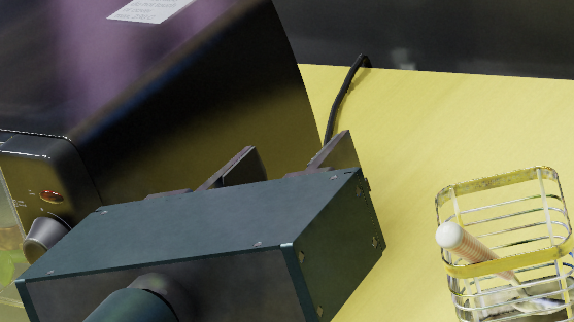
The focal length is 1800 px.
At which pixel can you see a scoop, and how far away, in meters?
(459, 240), 0.983 meters

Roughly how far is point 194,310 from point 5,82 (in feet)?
1.295

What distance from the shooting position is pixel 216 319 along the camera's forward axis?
2.628 ft

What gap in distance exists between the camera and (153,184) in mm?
1099

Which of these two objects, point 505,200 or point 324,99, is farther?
point 324,99

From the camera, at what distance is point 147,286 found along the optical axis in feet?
2.598

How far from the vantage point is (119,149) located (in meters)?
1.079

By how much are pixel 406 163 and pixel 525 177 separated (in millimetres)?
268

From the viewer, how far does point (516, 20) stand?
4.796 ft

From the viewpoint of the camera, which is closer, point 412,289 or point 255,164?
point 255,164

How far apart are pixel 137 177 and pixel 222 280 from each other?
1.010ft

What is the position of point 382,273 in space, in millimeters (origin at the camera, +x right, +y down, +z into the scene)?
(66, 77, 1228)

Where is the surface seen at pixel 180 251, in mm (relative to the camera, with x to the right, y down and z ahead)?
(-48, 41, 803)

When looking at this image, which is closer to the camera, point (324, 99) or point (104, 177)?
point (104, 177)

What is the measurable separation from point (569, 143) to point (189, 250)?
57.9 centimetres

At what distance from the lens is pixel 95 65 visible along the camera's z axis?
3.742ft

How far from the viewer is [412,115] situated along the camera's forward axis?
4.677ft

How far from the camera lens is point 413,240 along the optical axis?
1.256m
